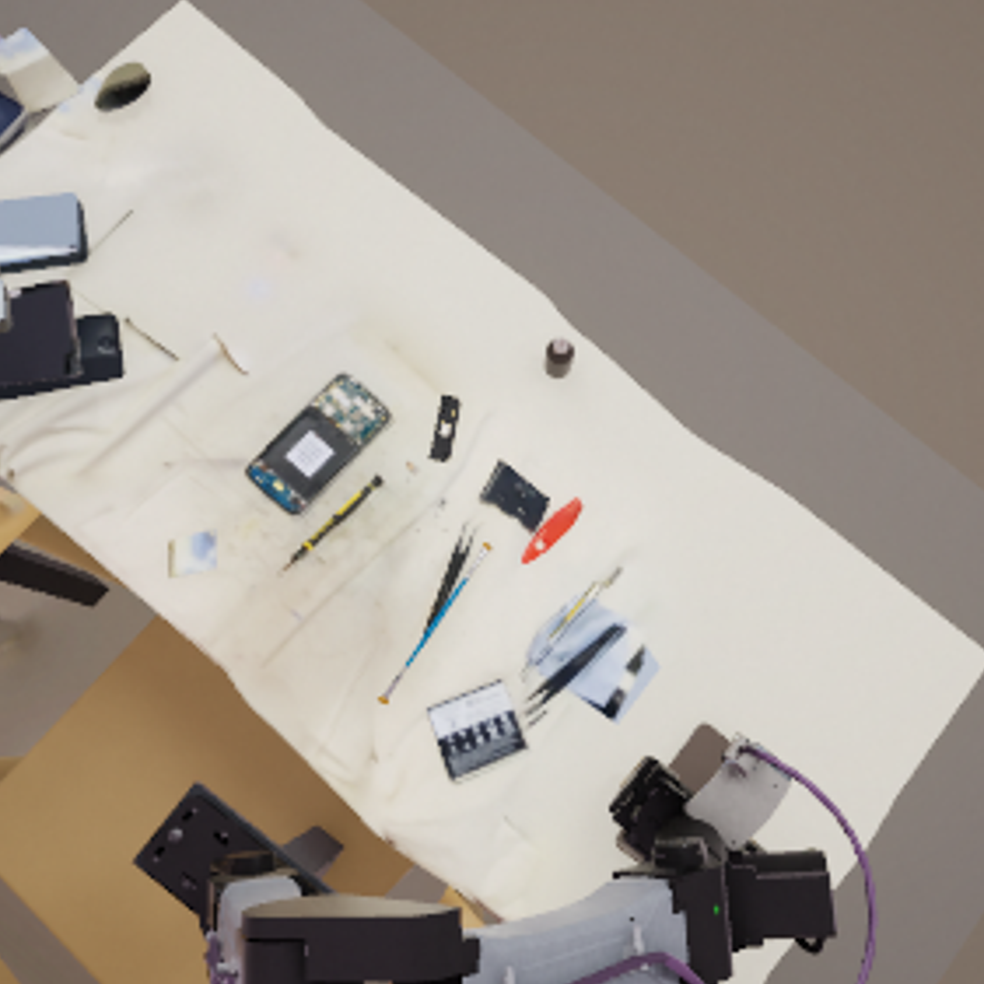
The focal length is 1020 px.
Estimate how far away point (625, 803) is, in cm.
84.1
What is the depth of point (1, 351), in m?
0.92
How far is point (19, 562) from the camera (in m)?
1.45
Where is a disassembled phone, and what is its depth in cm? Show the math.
Position in the image: (281, 481)
Edges: (269, 497), (367, 390)
Apparent size = √((367 - 269)² + (497 - 390)²) = 145 px
Physical size ≈ 13.7 cm
Depth = focal length · physical size / apparent size = 1020 · 13.7 / 145 = 96.4 cm
